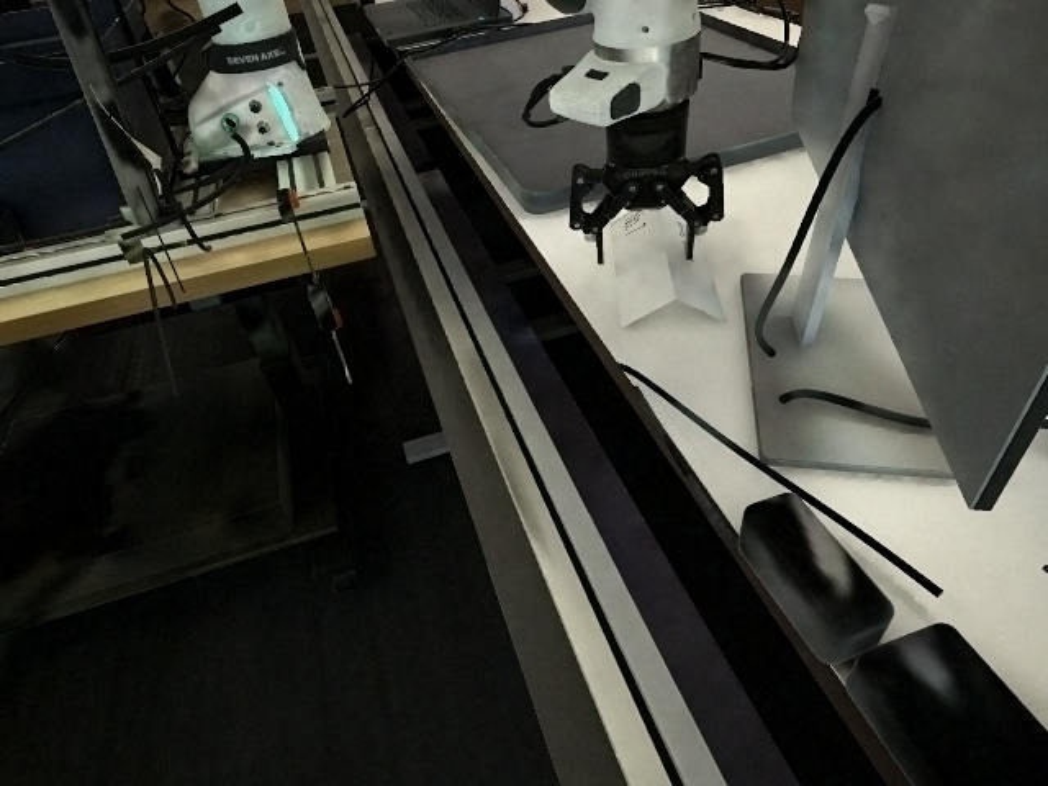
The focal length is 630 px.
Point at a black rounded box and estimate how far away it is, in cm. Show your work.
Position in the image: (791, 547)
Edges: (776, 603), (846, 550)
Span in pixels = √((846 - 776)² + (603 - 550)²) = 88 px
Actual span ≈ 5.4 cm
Depth = focal length × actual span / span in pixels = 630 × 5.4 / 88 = 38.7 cm
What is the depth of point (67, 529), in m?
1.177
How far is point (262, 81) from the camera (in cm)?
89.7
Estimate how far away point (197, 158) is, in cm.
92.0
